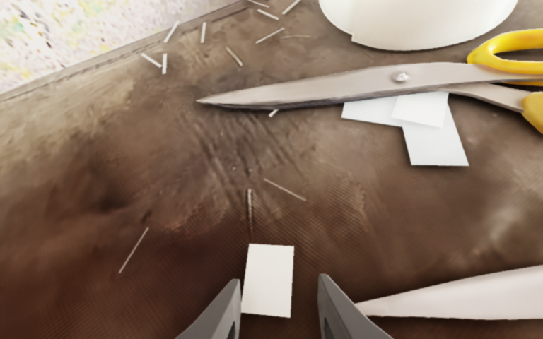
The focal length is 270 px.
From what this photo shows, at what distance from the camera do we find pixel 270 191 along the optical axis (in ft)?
0.486

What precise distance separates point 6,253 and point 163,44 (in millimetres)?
183

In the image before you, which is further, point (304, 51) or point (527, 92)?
point (304, 51)

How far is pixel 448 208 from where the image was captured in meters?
0.129

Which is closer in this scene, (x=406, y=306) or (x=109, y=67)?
(x=406, y=306)

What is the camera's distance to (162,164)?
16.9 cm

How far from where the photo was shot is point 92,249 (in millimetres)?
147

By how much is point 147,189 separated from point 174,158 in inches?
0.96

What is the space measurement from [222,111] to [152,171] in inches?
2.32

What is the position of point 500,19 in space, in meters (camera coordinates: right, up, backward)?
(0.152, 0.100, -0.179)

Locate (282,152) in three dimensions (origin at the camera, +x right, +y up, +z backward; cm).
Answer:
(0.6, 1.0, -15.9)

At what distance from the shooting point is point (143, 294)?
131mm

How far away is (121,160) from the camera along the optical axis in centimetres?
17.5

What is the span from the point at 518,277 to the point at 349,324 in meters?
0.086

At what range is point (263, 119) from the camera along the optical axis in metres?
0.174

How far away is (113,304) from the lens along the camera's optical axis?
131mm

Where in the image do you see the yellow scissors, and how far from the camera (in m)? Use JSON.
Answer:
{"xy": [322, 94], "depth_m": 0.167}

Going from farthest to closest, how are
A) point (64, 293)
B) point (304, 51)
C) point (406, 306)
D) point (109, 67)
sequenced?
point (109, 67), point (304, 51), point (64, 293), point (406, 306)
